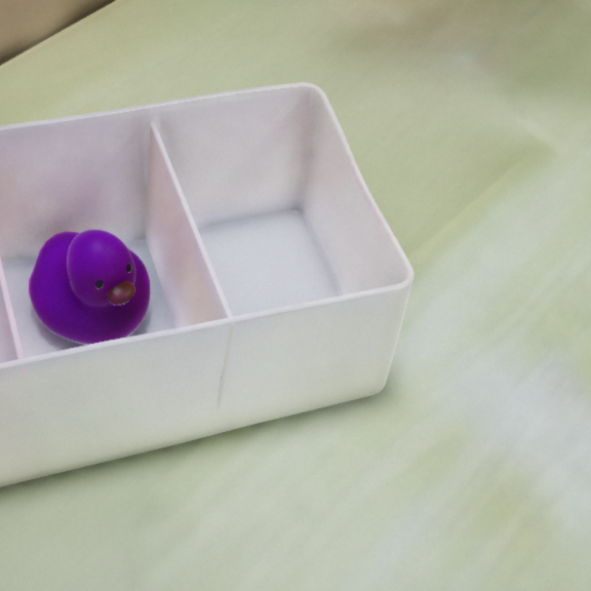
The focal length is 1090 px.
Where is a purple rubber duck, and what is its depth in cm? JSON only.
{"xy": [90, 266], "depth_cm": 42.4}
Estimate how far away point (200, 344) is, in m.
0.39
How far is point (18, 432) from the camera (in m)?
0.39
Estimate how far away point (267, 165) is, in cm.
49.3
